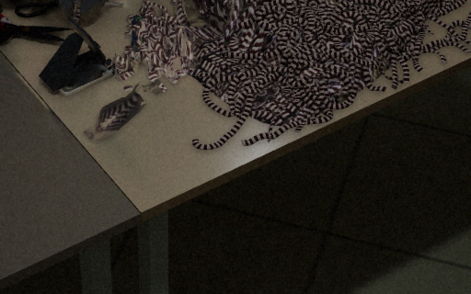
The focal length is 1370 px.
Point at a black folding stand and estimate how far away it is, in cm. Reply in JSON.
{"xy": [68, 64], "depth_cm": 250.6}
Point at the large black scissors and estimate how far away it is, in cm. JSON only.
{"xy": [35, 34], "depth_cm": 262.2}
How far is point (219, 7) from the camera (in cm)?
265.7
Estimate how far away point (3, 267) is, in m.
2.221
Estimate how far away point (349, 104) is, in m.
2.518
